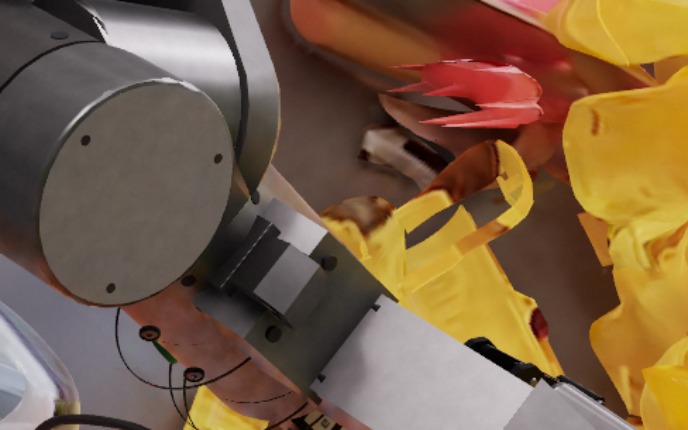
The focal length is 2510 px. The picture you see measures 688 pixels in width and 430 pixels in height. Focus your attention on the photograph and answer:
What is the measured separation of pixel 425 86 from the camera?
1.203m

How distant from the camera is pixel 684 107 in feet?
3.766

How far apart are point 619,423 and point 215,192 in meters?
0.118

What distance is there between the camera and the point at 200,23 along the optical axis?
65.8cm

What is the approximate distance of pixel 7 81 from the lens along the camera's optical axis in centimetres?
61.3

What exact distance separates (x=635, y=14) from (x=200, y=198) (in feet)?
1.825

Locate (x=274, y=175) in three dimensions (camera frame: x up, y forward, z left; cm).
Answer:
(1.1, 68.0, 1.9)

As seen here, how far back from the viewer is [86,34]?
0.631 meters

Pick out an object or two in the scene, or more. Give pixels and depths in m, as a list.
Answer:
- yellow plastic toy [471, 167]: 1.137 m

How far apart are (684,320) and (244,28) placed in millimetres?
507

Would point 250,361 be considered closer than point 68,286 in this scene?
No

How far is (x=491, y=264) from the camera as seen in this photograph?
1.162m

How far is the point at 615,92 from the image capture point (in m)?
1.145

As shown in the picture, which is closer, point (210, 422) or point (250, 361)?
point (250, 361)

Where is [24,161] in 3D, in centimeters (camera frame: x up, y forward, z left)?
(1.3, 59.7, 7.6)

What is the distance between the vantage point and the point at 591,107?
1149 mm

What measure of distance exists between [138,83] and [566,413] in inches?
5.42
